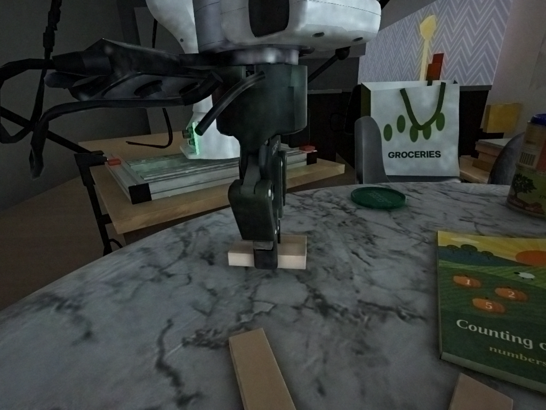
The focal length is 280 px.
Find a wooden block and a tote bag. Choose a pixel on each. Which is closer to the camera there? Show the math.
Wooden block: pixel (254, 375), depth ≈ 17.0 cm
Tote bag: pixel (423, 113), depth ≈ 138.2 cm
Depths: 17.0 < 138.2
Closer to the camera: wooden block
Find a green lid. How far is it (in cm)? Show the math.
Location: (383, 202)
Edge pixels: (350, 198), (406, 198)
Size in the image = 406 − 350 = 56 px
True size ≈ 8.8 cm
Distance from the camera = focal length × true size / size in the image = 280 × 8.8 / 56 = 44.0 cm
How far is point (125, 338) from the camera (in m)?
0.219
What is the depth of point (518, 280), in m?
0.251
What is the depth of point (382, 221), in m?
0.393
